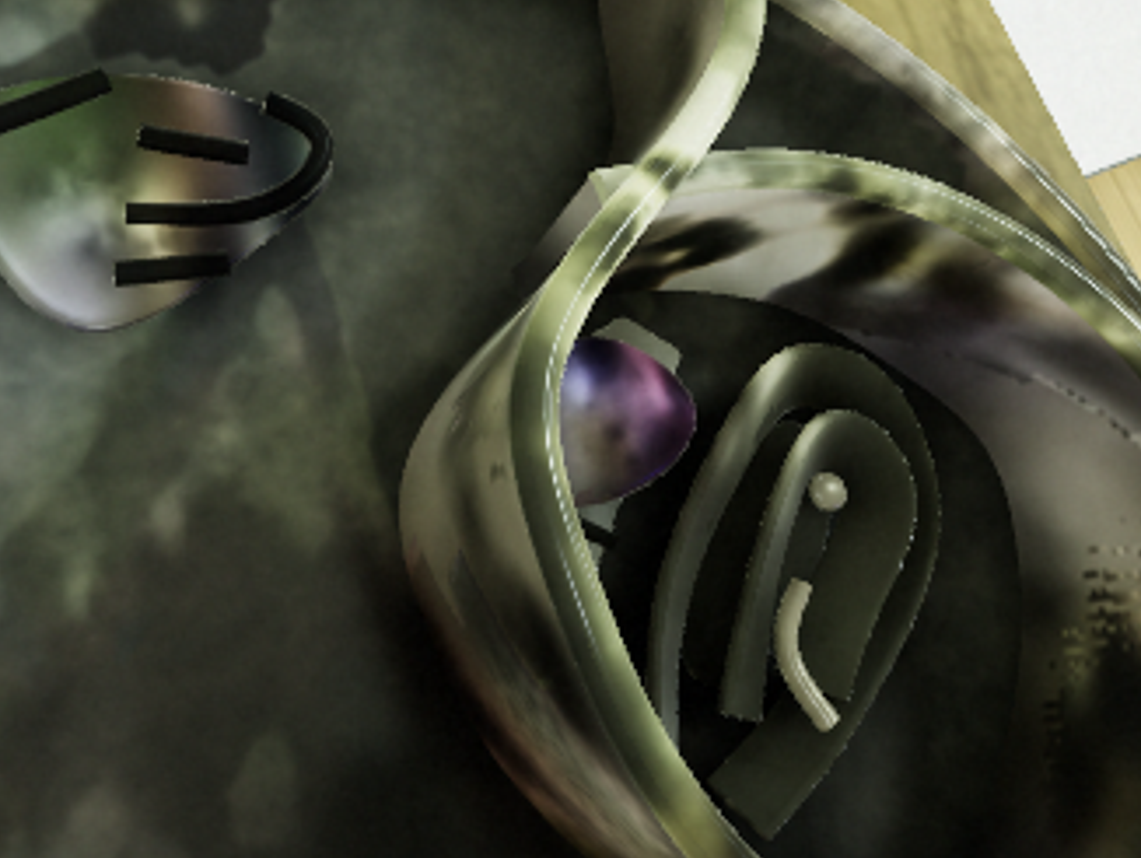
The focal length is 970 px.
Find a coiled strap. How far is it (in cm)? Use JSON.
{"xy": [757, 513], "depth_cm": 14.6}
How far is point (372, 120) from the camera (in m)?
0.152
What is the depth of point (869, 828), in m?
0.140
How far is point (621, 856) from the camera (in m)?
0.120
